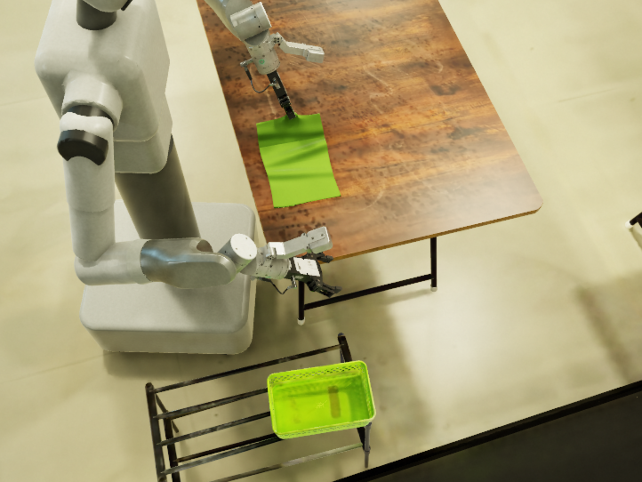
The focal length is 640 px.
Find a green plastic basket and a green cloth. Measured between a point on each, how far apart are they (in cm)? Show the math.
Green plastic basket: pixel (316, 396), depth ≈ 172.0 cm
Green cloth: pixel (304, 154), depth ≈ 166.0 cm
Difference across the image ≈ 64.1 cm
Depth difference = 172.0 - 166.0 = 6.0 cm
Total distance = √(difference across the image² + depth difference²) = √(64.1² + 6.0²) = 64.4 cm
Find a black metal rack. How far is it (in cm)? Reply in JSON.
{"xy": [157, 447], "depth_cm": 164.8}
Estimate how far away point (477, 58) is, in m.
2.883
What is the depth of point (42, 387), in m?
2.097
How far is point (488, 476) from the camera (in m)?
2.042
